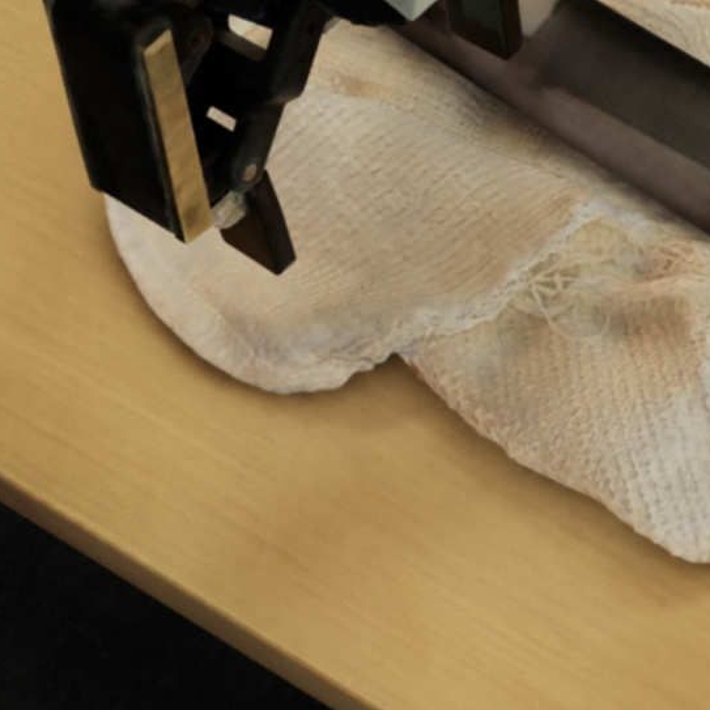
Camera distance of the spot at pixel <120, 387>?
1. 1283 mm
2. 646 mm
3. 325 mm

2. 646 mm

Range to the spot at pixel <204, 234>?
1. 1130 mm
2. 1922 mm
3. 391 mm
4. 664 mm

4. 664 mm

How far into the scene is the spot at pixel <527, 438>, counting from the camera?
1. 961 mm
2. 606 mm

2. 606 mm

